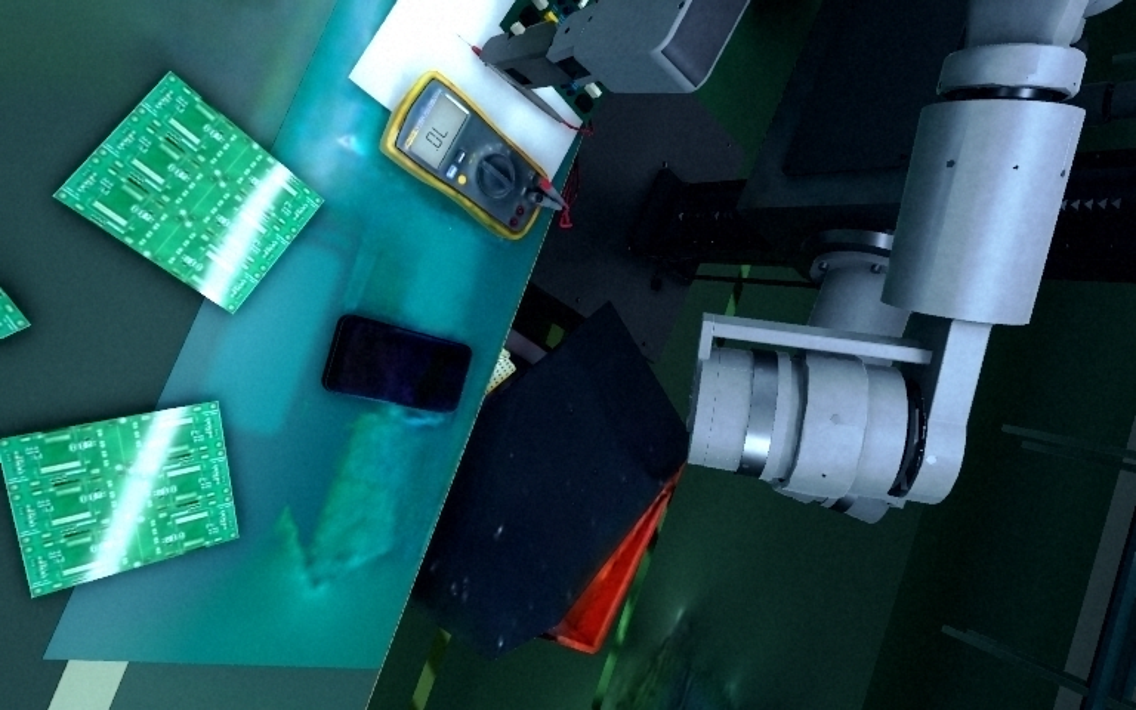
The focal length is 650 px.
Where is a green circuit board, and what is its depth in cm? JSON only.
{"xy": [154, 160], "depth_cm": 50.7}
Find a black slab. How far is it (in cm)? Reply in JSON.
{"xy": [395, 364], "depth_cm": 65.3}
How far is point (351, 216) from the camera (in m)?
0.617
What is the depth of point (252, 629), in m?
0.618
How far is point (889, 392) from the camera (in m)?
0.355
